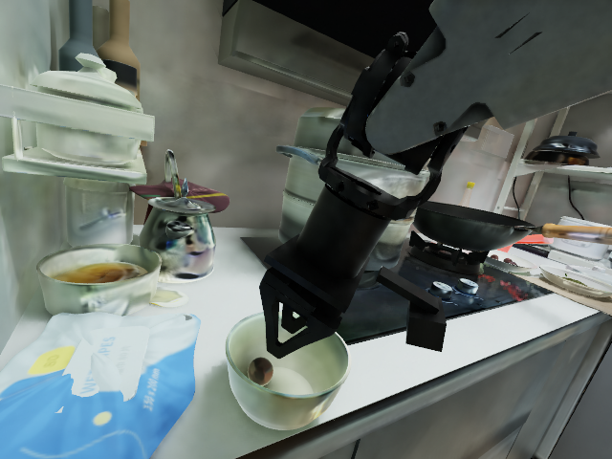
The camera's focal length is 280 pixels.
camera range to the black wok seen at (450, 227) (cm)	70.1
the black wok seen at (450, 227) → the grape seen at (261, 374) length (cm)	60.3
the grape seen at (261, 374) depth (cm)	27.5
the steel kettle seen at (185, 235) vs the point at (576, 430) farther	point at (576, 430)
